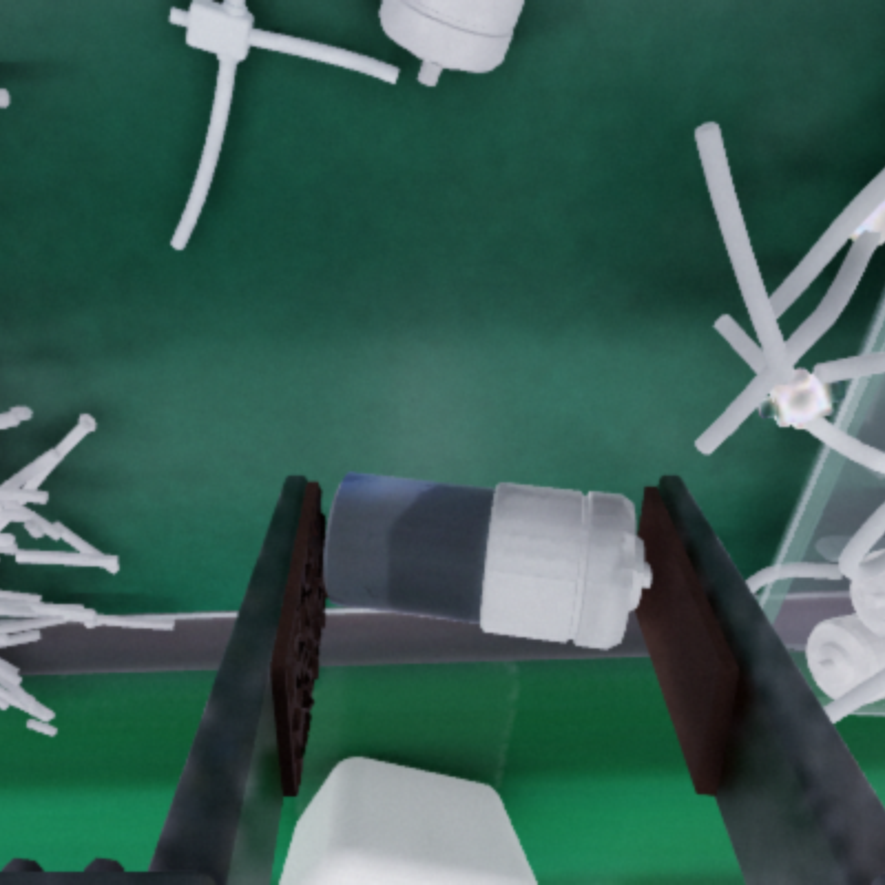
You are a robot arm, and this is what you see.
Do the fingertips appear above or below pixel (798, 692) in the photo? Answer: Above.
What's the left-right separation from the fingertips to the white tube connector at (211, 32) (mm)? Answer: 56 millimeters left.
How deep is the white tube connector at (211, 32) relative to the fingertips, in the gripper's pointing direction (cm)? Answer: Approx. 7.3 centimeters.
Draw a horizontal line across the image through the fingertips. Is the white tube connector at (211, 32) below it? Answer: No.
